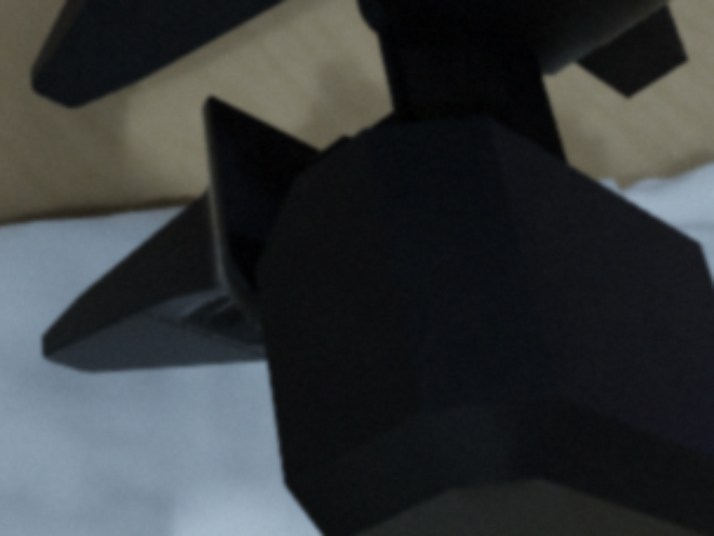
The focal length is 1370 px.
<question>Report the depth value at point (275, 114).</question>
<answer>31 cm</answer>
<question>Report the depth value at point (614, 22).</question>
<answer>18 cm</answer>
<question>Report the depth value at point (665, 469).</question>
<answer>14 cm</answer>
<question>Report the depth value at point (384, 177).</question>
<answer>14 cm</answer>
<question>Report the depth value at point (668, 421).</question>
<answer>14 cm</answer>
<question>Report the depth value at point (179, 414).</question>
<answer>26 cm</answer>
